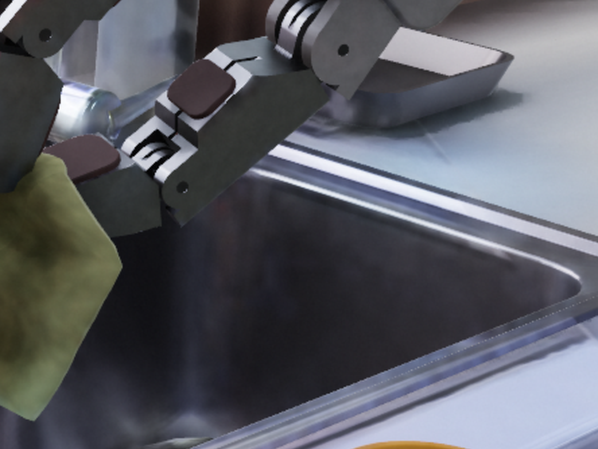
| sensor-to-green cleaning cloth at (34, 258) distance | 2.9ft. |
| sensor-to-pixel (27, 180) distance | 2.9ft. |
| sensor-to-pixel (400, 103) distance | 5.6ft. |
